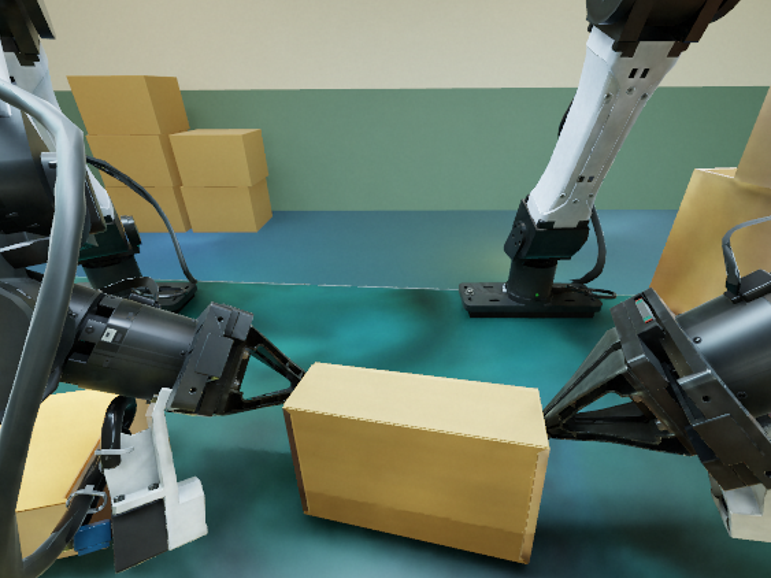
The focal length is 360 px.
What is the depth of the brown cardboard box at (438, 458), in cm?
22.9
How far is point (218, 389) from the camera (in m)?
0.234
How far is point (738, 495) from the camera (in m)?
0.199
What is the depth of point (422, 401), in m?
0.237
